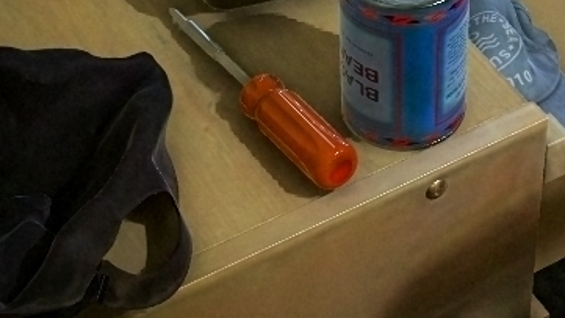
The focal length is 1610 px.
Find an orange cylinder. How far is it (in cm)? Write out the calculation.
Location: (285, 126)
Opposite edges: (242, 111), (275, 76)
Size in the image = √((275 - 242)² + (111 - 76)²) = 48 px
Real size ≈ 2.8 cm
Depth = focal length · real size / size in the image = 1610 · 2.8 / 48 = 93.9 cm
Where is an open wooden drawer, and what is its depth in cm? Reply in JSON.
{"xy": [553, 152], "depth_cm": 98.5}
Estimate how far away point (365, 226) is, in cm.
91.9
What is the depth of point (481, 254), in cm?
100.7
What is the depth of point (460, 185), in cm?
94.8
